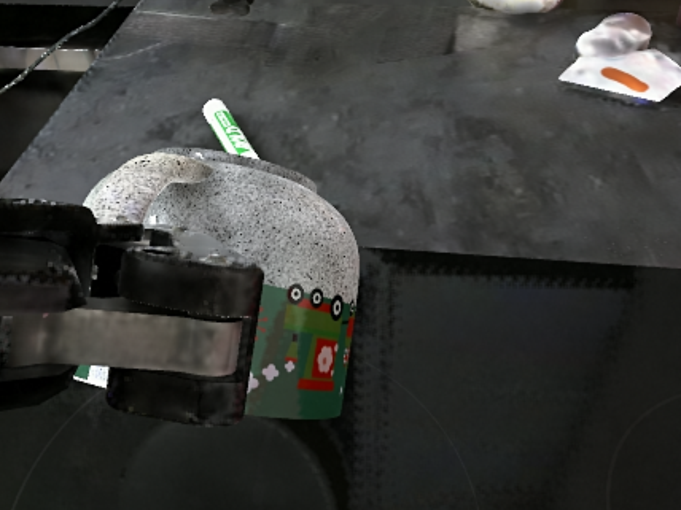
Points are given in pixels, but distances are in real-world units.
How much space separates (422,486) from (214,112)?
0.332 metres

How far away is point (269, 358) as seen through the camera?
0.736 feet

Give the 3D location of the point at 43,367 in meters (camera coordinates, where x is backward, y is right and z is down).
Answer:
(-0.099, -0.045, 0.017)

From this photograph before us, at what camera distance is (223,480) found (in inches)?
11.98

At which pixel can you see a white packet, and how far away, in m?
[627,77], 0.565 m

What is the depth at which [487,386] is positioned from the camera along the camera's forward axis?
0.346m

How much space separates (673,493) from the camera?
12.04 inches

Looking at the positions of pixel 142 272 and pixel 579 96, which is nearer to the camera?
pixel 142 272

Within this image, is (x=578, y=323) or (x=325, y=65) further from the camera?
(x=325, y=65)

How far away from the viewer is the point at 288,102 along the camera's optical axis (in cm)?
56.4

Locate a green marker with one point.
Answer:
(223, 124)

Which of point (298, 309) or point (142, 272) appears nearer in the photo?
point (142, 272)

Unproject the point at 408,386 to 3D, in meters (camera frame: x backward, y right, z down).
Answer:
(-0.345, 0.034, 0.067)

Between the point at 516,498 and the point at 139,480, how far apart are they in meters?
0.169

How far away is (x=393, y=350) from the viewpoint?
0.362 m

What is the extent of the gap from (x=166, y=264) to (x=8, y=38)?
1.091m

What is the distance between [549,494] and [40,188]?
1.261ft

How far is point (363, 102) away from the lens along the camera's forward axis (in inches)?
22.20

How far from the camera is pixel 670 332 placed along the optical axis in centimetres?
37.4
